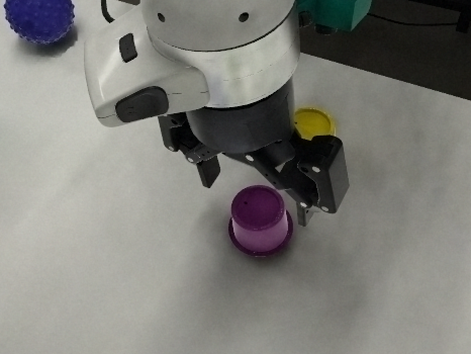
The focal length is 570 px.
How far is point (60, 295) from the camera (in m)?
0.518
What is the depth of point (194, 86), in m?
0.311
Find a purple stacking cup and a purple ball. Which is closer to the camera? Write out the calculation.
Purple stacking cup: at (248, 229), depth ≈ 48.5 cm
Purple ball: at (39, 22), depth ≈ 69.4 cm
Comparison: 48.5 < 69.4
Answer: purple stacking cup
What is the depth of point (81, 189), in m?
0.591
